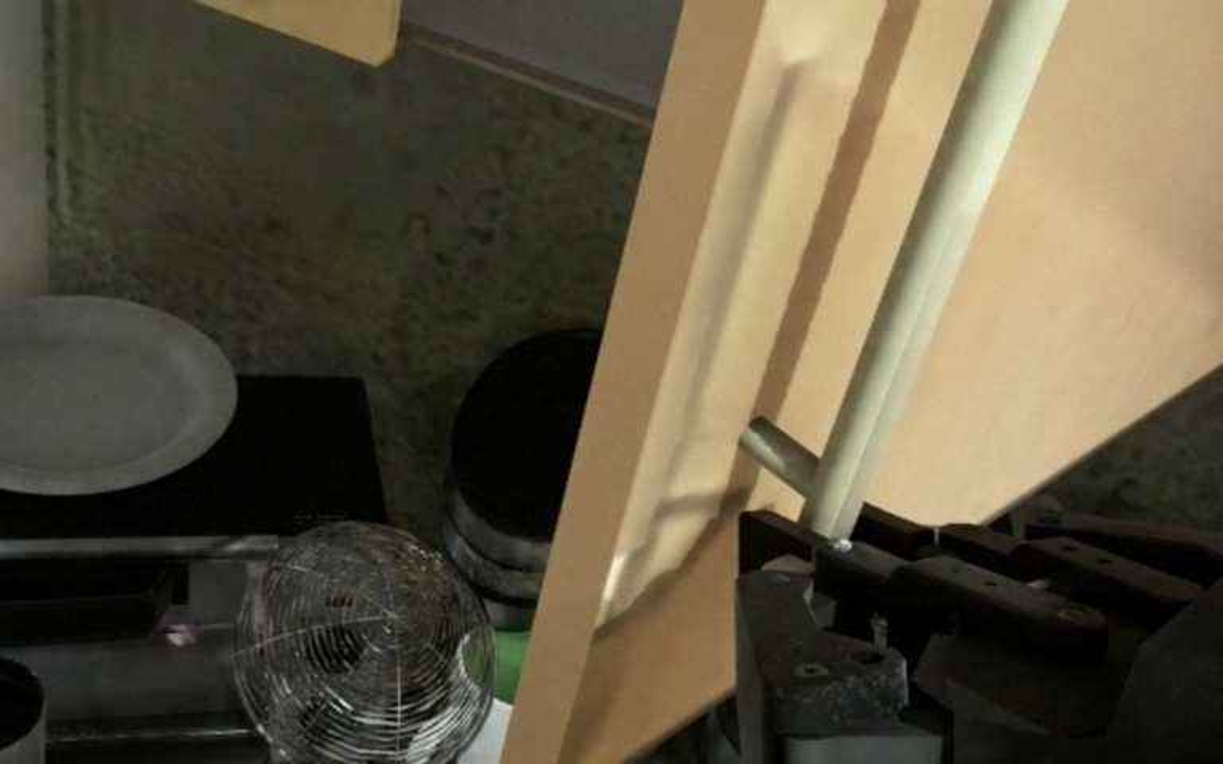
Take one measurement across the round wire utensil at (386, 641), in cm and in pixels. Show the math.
True size: about 15.2 cm
Edges: (232, 641), (496, 641)
Apparent size = 496 - 232 = 264 px
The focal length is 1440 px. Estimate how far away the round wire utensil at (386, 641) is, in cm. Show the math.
Depth = focal length * true size / apparent size = 1440 * 15.2 / 264 = 82.9 cm
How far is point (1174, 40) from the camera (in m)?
0.372
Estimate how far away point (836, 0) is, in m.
0.251
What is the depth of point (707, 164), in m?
0.257
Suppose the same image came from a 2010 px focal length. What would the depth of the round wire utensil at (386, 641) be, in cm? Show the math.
Depth = focal length * true size / apparent size = 2010 * 15.2 / 264 = 115.7 cm
